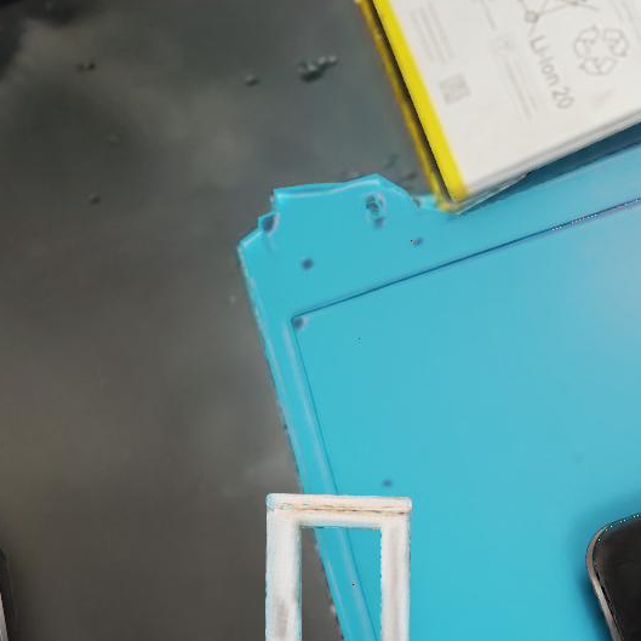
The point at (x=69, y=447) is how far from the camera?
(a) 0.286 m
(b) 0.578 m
(a) 0.286 m
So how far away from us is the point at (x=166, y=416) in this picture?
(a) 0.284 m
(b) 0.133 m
(a) 0.284 m
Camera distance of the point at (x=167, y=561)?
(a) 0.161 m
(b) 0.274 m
(b) 0.274 m
